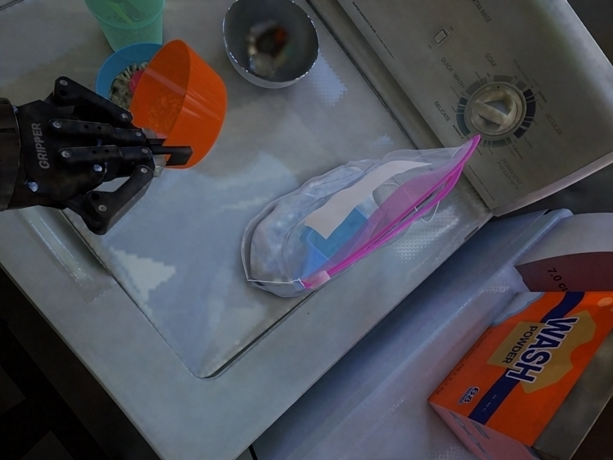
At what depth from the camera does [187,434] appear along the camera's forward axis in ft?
1.576

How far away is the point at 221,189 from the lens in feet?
1.717

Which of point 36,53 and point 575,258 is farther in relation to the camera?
point 575,258

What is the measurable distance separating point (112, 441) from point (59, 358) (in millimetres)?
298

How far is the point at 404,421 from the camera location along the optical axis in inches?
21.82

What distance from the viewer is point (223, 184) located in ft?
1.722

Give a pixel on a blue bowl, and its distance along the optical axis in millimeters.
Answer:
(142,55), 492 millimeters

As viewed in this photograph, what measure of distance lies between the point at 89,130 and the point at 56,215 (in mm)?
238

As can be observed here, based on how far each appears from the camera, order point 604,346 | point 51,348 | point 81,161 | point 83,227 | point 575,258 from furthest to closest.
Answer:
point 51,348 > point 575,258 > point 83,227 > point 604,346 > point 81,161

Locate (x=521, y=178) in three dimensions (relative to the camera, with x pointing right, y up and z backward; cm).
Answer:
(29.3, 7.0, -56.2)

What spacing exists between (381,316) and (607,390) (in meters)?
0.256

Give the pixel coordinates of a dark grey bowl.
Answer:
[283,36]

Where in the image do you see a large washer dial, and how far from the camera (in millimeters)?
(491,118), 528 millimeters

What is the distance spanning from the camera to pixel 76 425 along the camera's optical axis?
44.83 inches

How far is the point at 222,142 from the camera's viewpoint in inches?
20.95

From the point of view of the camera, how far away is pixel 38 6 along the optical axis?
506 millimetres

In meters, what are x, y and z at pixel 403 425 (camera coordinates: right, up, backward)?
(0.131, -0.263, -0.553)

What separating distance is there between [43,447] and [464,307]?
1280 mm

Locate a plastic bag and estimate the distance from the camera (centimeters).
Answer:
[326, 232], 36.3 centimeters

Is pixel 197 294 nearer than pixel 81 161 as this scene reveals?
No

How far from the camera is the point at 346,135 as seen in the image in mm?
585
